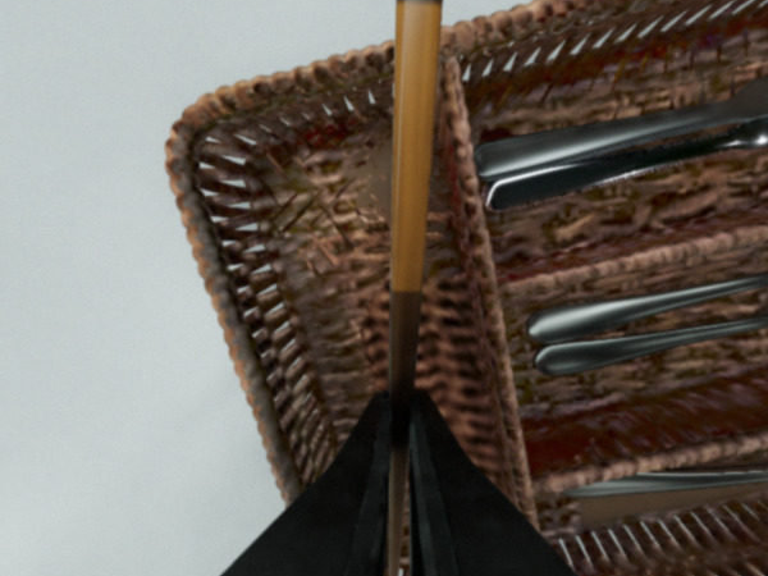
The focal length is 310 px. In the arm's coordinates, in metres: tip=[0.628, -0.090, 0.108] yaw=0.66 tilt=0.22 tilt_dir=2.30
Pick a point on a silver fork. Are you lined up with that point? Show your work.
Silver fork: pixel (613, 312)
Where the gripper would land: (403, 338)
Offset right in the image ≈ 0.094 m
Offset up in the image ≈ 0.020 m
Image right, in the arm's axes = (cos(yaw), sin(yaw)) = (cos(0.66), sin(0.66)) = (0.790, 0.613)
Image up, in the arm's axes = (-sin(yaw), cos(yaw)) = (-0.613, 0.790)
Move = offset right × image right + offset up × image up = 0.094 × (0.790, 0.613) + 0.020 × (-0.613, 0.790) = (0.062, 0.073) m
New position = tip + move = (0.628, -0.090) + (0.062, 0.073) = (0.690, -0.017) m
Distance to move = √(0.062² + 0.073²) = 0.096 m
Lined up (within 0.02 m)? 0.096 ≥ 0.02, so no
